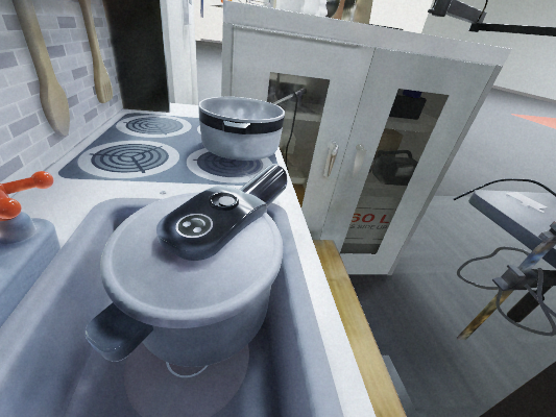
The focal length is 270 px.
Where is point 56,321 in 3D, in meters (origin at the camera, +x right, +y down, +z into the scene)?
(-0.144, 0.074, 0.173)

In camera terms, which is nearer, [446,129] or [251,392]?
[251,392]

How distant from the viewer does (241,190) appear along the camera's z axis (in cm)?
24.4

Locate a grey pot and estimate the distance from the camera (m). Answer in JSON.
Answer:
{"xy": [249, 129], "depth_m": 0.343}

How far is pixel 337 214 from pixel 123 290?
1058 mm

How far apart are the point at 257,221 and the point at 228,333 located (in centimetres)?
8.6

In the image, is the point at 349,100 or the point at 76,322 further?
the point at 349,100

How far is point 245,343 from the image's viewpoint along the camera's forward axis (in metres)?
0.216

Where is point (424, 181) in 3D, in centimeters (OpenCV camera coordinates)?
(60.8, -11.1, 112.4)

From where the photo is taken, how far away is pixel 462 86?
3.012ft

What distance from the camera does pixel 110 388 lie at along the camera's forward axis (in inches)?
7.64

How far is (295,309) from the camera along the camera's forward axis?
0.606 ft

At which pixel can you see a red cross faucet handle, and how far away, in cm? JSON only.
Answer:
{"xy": [6, 209], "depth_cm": 14.9}

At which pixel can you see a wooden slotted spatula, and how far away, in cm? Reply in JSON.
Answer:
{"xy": [100, 70], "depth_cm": 39.8}

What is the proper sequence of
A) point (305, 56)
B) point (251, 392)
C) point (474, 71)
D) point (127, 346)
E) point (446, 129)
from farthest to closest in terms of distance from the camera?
point (446, 129) > point (474, 71) > point (305, 56) > point (251, 392) > point (127, 346)

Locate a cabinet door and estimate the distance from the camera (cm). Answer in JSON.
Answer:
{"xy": [379, 157], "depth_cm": 103.6}

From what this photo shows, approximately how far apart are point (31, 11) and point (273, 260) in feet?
1.094

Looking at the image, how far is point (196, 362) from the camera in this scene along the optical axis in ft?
0.652

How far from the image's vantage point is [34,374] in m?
0.153

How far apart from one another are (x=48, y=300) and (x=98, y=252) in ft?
0.207

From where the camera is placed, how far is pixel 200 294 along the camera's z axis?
0.165 metres
